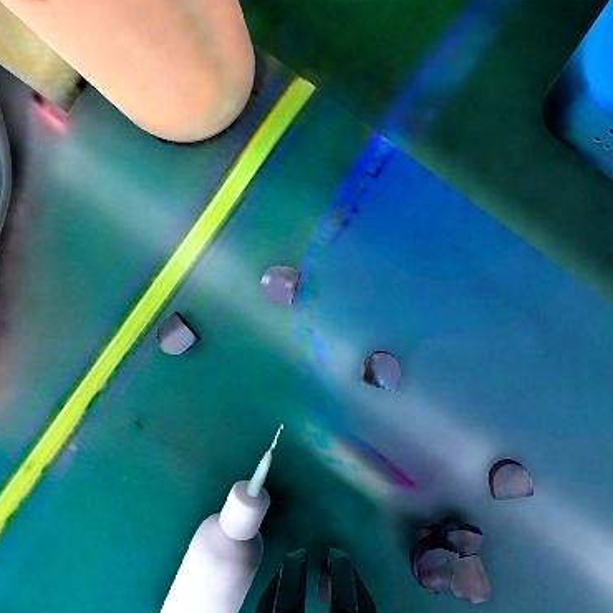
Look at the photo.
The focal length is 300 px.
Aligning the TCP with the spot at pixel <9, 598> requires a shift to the left.
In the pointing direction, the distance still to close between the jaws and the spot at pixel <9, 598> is 1.2 cm.
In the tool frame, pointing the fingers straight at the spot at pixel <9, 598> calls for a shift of 16.2 cm left and 2.9 cm down.
